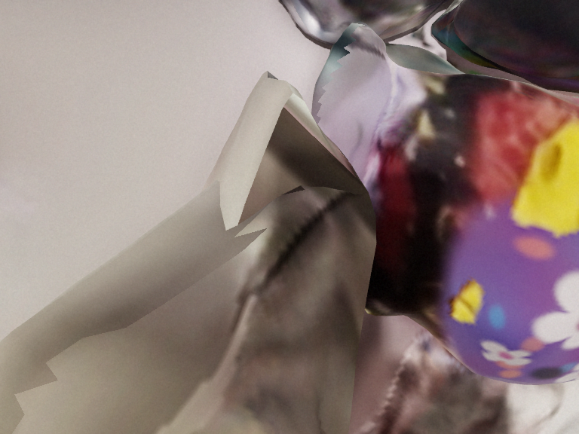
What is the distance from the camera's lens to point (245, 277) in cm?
11.9

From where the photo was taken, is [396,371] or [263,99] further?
[396,371]

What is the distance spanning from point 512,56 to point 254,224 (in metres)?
0.136

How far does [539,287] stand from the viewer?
0.529 ft

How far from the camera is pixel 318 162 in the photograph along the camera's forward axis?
5.95 inches

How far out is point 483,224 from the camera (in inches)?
6.62

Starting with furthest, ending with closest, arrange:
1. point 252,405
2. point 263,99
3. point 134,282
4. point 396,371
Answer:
1. point 396,371
2. point 263,99
3. point 134,282
4. point 252,405

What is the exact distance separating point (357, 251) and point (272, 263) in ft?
0.091

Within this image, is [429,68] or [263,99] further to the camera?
[429,68]

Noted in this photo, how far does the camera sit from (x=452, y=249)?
176mm

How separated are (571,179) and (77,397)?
13.6 centimetres

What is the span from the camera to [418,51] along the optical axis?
23.9 centimetres

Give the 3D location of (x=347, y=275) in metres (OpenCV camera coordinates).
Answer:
(0.014, 0.014, 0.137)

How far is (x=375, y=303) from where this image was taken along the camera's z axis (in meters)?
0.188

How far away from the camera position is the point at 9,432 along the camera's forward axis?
0.315 ft

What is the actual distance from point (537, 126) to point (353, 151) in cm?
6.3

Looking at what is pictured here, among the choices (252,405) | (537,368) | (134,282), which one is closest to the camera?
(252,405)

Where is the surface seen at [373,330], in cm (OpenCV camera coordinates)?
(3.7, 4.9, 25.0)

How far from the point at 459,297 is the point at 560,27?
105mm

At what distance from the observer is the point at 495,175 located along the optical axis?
0.547ft

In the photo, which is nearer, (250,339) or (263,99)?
(250,339)

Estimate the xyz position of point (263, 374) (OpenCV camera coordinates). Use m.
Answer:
(-0.005, 0.029, 0.107)

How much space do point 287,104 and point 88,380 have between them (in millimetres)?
80
